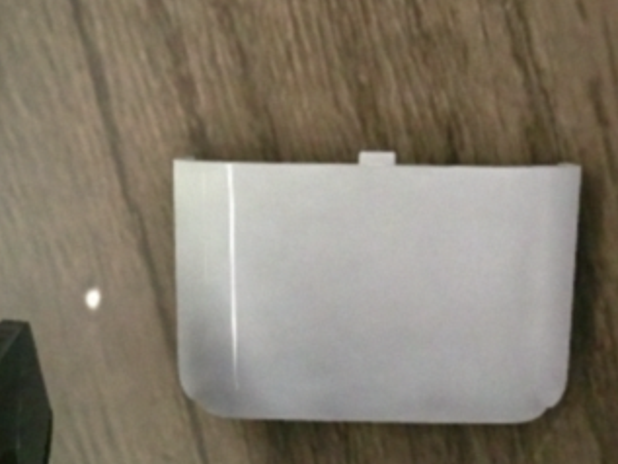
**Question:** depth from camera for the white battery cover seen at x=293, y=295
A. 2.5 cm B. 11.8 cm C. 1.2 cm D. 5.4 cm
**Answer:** B. 11.8 cm

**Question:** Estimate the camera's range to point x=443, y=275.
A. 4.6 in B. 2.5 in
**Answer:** A. 4.6 in

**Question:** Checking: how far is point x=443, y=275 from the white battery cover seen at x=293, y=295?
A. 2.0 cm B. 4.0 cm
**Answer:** A. 2.0 cm

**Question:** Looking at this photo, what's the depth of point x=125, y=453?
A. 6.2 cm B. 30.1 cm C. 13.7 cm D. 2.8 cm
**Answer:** C. 13.7 cm

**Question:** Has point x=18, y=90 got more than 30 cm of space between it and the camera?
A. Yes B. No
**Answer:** B. No

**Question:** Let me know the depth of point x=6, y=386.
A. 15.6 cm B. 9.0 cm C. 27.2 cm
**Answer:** B. 9.0 cm

